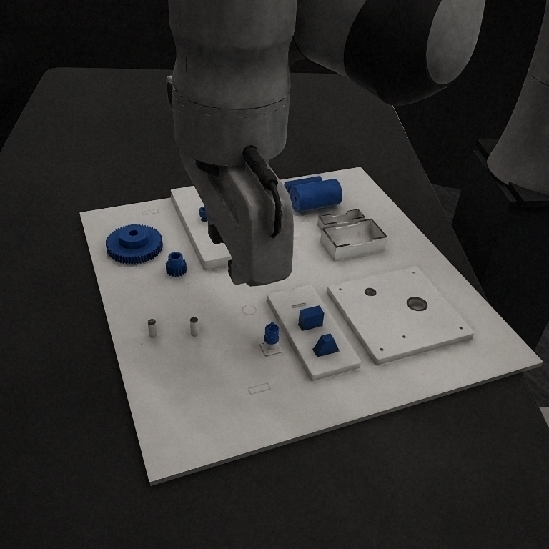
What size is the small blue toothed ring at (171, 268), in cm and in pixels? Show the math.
True size ≈ 2.7 cm
Opposite edges: (176, 251), (176, 276)
Size in the image = 276 − 251 = 25 px
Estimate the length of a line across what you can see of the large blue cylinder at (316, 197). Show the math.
True size ≈ 3.3 cm
Opposite edges: (313, 182), (318, 208)
Size in the image = √((318 − 313)² + (208 − 182)²) = 26 px
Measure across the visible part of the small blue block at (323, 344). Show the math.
True size ≈ 2.1 cm
Opposite edges: (313, 347), (335, 341)
Size in the image = √((335 − 313)² + (347 − 341)²) = 23 px
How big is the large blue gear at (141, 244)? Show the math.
True size ≈ 6.3 cm
Opposite edges: (105, 244), (162, 244)
Size in the image = 162 − 105 = 57 px
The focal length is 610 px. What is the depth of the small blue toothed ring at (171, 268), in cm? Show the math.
Depth = focal length × true size ÷ size in the image = 610 × 2.7 ÷ 25 = 65.9 cm
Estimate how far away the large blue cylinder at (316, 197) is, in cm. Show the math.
Depth = focal length × true size ÷ size in the image = 610 × 3.3 ÷ 26 = 77.4 cm
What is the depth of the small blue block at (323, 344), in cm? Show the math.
Depth = focal length × true size ÷ size in the image = 610 × 2.1 ÷ 23 = 55.7 cm
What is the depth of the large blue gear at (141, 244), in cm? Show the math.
Depth = focal length × true size ÷ size in the image = 610 × 6.3 ÷ 57 = 67.4 cm
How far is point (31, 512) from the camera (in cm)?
45.8
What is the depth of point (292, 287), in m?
0.658
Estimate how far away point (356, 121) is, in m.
0.983
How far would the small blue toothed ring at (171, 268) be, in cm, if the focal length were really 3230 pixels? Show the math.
Depth = focal length × true size ÷ size in the image = 3230 × 2.7 ÷ 25 = 348.8 cm
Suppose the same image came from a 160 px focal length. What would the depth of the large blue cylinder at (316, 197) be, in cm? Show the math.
Depth = focal length × true size ÷ size in the image = 160 × 3.3 ÷ 26 = 20.3 cm
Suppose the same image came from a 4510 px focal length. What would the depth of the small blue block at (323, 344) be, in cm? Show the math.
Depth = focal length × true size ÷ size in the image = 4510 × 2.1 ÷ 23 = 411.8 cm
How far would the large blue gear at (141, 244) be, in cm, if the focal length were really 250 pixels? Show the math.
Depth = focal length × true size ÷ size in the image = 250 × 6.3 ÷ 57 = 27.6 cm
